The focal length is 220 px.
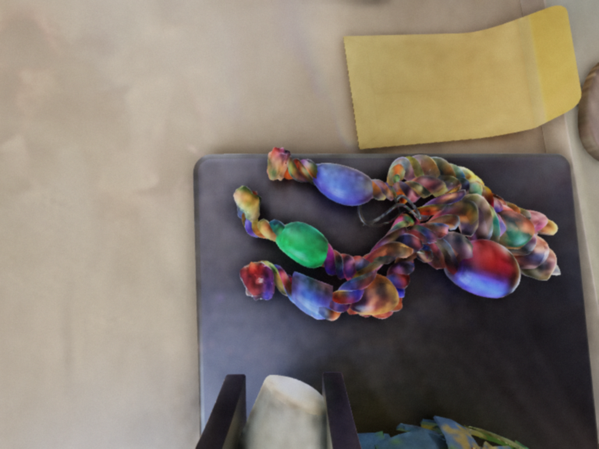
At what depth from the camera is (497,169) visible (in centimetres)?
14.1

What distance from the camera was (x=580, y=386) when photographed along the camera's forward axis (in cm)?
14.0

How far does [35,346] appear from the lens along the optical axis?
12.1cm

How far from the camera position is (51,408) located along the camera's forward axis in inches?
4.75

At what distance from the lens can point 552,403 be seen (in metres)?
0.138

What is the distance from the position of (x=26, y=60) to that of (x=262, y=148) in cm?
14.4

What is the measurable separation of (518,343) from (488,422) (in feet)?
0.168

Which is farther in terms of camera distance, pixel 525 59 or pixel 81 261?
pixel 525 59

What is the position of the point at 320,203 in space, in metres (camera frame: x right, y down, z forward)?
(0.012, -0.012, 0.126)

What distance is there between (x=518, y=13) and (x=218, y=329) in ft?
1.017

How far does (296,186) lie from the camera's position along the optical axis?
4.92 inches

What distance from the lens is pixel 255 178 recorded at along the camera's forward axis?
0.123 metres

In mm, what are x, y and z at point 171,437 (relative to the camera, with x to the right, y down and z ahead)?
(-75, 125, 127)

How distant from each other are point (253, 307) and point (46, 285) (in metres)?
0.119

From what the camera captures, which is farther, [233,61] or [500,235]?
[233,61]

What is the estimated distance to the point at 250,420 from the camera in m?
0.072
